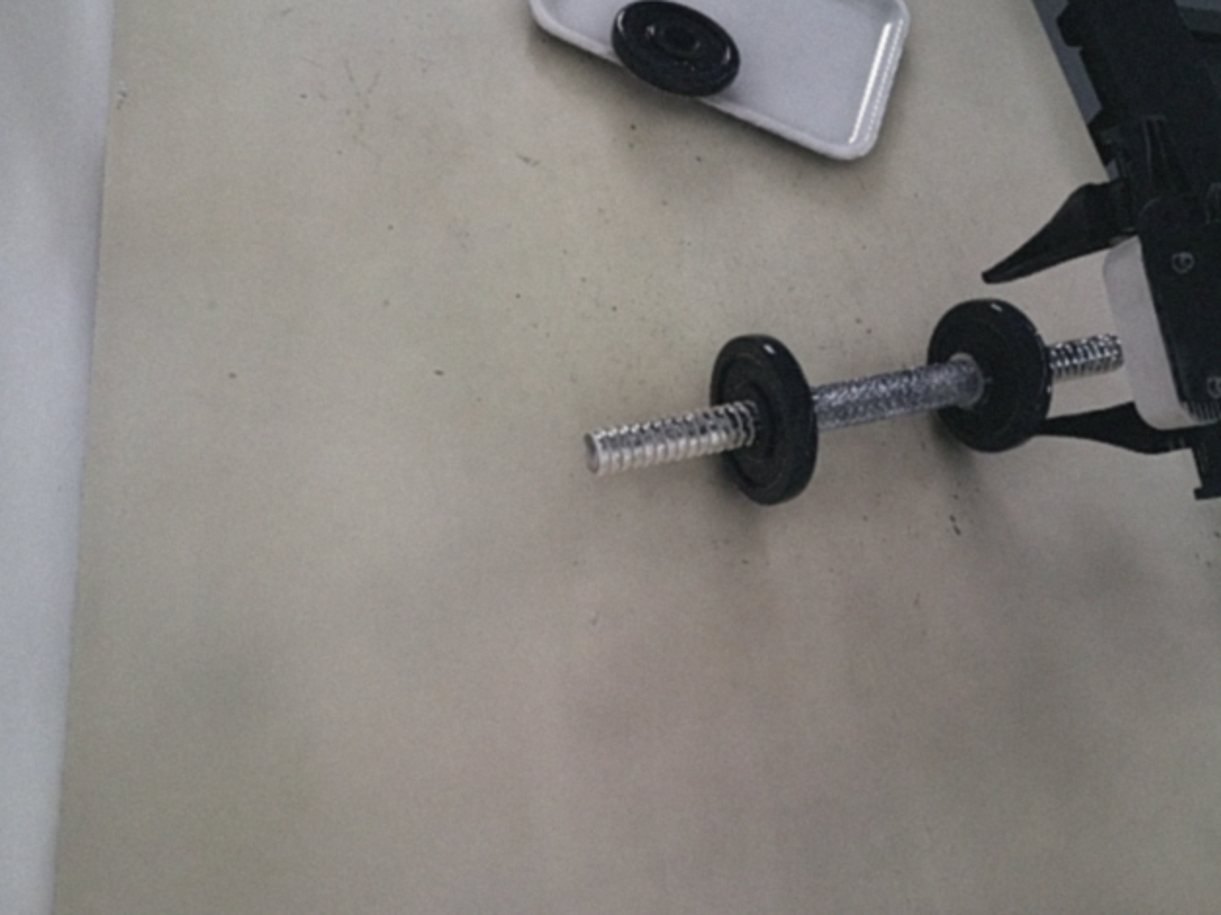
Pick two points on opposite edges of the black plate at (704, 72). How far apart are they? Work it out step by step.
Real size ≈ 9.1 cm
Edge pixels: (612, 24), (737, 73)
Apparent size = √((737 - 612)² + (73 - 24)²) = 134 px
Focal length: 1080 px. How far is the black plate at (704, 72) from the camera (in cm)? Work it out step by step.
Depth = focal length · real size / apparent size = 1080 · 9.1 / 134 = 73.3 cm
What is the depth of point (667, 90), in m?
0.726
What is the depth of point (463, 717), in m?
0.530
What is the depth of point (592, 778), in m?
0.531
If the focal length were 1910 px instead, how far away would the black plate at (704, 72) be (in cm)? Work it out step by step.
Depth = focal length · real size / apparent size = 1910 · 9.1 / 134 = 129.7 cm
